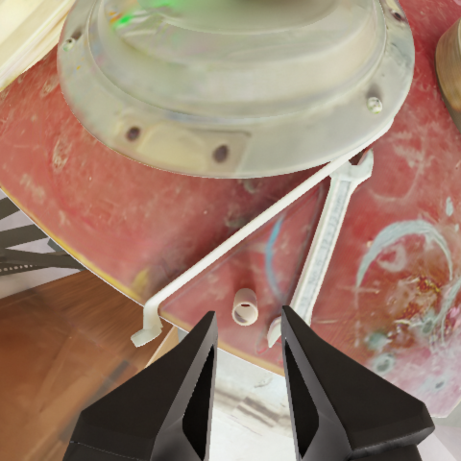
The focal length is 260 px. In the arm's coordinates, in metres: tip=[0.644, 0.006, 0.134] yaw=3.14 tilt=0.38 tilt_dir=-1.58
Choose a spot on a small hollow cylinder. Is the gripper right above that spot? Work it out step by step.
Small hollow cylinder: pixel (240, 314)
Spot straight below the gripper: (249, 291)
Gap right in the image ≈ -0.005 m
Gap up in the image ≈ -0.008 m
Image right, in the arm's axes = (cos(yaw), sin(yaw)) = (cos(3.14), sin(3.14)) = (-1.000, 0.002)
Image up, in the arm's axes = (-sin(yaw), cos(yaw)) = (-0.002, -1.000)
Move = gap right × image right + gap up × image up = -0.005 × (-1.000, 0.002) + (-0.008) × (-0.002, -1.000) = (0.005, 0.008) m
Target = tip + move = (0.644, 0.006) + (0.005, 0.008) = (0.649, 0.014) m
Length of the move = √(0.005² + 0.008²) = 0.009 m
Lined up (within 0.02 m)? 0.009 < 0.02, so yes
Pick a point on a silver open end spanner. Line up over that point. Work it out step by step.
Silver open end spanner: pixel (342, 183)
Spot straight below the gripper: (249, 291)
Gap right in the image ≈ 0.055 m
Gap up in the image ≈ 0.065 m
Image right, in the arm's axes = (cos(yaw), sin(yaw)) = (cos(3.14), sin(3.14)) = (-1.000, 0.002)
Image up, in the arm's axes = (-sin(yaw), cos(yaw)) = (-0.002, -1.000)
Move = gap right × image right + gap up × image up = 0.055 × (-1.000, 0.002) + 0.065 × (-0.002, -1.000) = (-0.055, -0.065) m
Target = tip + move = (0.644, 0.006) + (-0.055, -0.065) = (0.589, -0.059) m
Length of the move = √((-0.055)² + (-0.065)²) = 0.085 m
Lined up before moving (within 0.02 m)? 0.085 ≥ 0.02, so no
